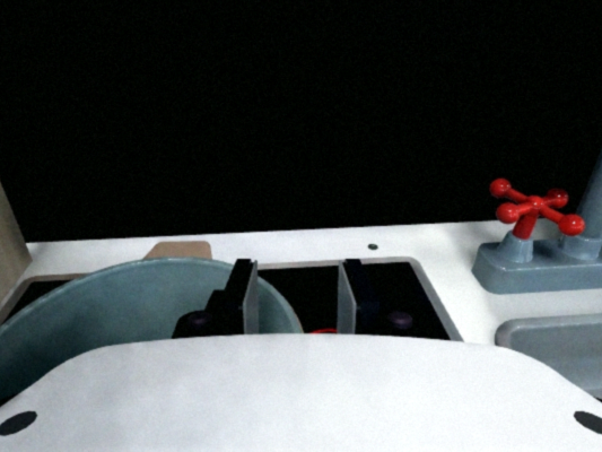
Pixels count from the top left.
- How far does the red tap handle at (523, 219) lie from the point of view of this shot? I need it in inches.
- About 10.3 in.
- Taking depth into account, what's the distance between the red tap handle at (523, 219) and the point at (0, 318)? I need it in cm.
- About 32.6 cm.
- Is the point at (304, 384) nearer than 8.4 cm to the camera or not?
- Yes.
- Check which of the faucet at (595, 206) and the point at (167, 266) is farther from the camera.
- The faucet at (595, 206).
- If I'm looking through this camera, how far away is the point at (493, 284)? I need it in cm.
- About 27.3 cm.
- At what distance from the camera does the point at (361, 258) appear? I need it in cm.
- About 30.8 cm.
